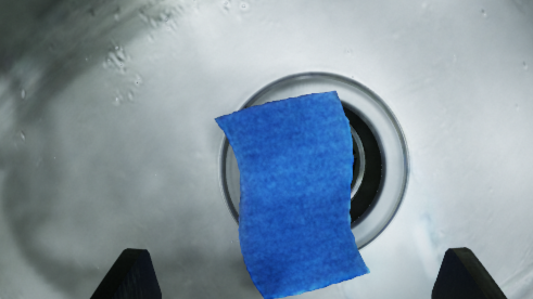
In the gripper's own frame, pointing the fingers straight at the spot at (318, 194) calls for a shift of 1.4 centimetres to the right and 1.2 centimetres down.
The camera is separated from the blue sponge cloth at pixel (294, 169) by 16.1 centimetres.
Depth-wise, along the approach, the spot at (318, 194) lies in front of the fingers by 7.0 centimetres.
